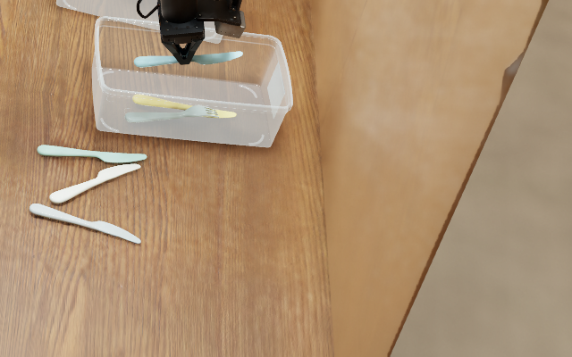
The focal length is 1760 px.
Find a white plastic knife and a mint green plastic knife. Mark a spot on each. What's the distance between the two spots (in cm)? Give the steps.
White plastic knife: pixel (105, 177), depth ~ 271.5 cm
Mint green plastic knife: pixel (68, 153), depth ~ 273.1 cm
Difference across the image ~ 6.9 cm
Depth difference = 273.1 - 271.5 = 1.6 cm
Straight-line distance = sqrt(difference across the image**2 + depth difference**2) = sqrt(6.9**2 + 1.6**2) = 7.1 cm
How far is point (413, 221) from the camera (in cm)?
227.4
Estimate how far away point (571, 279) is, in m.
3.977
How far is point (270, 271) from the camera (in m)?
2.667
